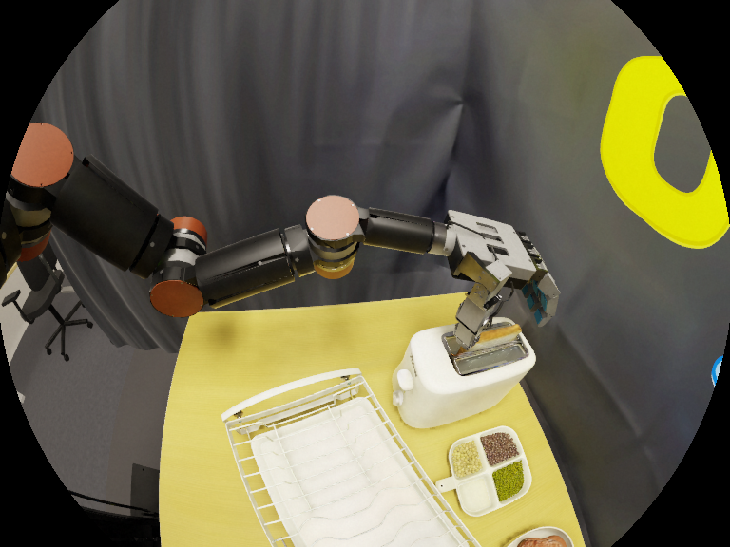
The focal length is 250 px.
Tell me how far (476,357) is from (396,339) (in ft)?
0.758

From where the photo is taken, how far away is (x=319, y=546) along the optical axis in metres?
0.225

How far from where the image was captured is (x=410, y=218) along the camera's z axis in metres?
0.294

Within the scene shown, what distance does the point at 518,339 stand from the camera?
391mm

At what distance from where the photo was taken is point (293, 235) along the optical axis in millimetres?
313

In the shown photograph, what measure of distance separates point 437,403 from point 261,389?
0.342m

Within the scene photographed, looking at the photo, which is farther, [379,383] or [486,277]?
[379,383]

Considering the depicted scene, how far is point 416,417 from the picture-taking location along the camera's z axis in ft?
1.231

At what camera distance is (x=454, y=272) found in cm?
29.1

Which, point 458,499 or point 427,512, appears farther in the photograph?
point 458,499

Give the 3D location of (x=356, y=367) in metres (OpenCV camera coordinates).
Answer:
(-0.017, 0.200, 0.516)

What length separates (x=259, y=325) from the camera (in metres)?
0.575

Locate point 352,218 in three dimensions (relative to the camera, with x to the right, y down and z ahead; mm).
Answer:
(-15, -66, 300)

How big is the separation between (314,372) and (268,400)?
0.113 metres

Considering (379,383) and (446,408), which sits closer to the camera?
(446,408)

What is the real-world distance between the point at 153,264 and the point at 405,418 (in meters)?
0.472

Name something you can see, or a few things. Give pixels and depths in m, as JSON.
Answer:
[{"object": "white toaster", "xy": [459, 385], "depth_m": 0.323}, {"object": "dish rack", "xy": [273, 391], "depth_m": 0.325}]

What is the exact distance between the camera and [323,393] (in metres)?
0.391
